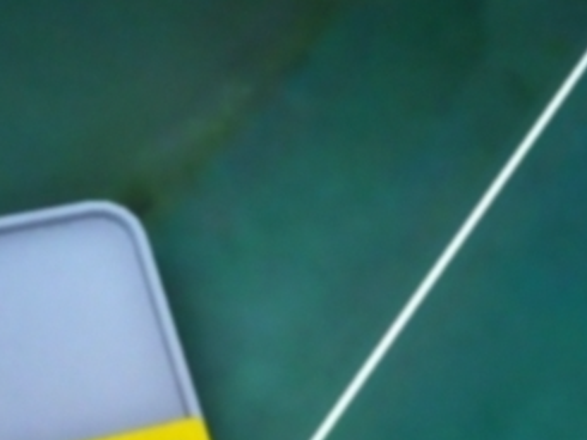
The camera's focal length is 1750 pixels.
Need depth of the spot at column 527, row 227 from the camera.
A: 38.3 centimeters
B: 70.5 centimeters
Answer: A
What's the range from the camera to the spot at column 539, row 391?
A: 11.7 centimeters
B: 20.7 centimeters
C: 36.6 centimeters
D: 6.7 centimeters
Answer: C
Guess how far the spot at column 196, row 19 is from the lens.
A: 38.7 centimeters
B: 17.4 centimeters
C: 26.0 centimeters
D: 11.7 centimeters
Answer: A
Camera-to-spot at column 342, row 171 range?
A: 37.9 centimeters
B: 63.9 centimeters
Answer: A
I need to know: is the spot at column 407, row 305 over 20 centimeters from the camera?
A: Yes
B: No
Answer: A
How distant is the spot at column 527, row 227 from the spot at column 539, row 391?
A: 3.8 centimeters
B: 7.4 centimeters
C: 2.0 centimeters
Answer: A
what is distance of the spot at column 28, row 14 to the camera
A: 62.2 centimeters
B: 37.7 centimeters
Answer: B
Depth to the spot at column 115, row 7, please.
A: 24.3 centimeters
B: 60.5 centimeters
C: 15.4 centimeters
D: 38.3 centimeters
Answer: D
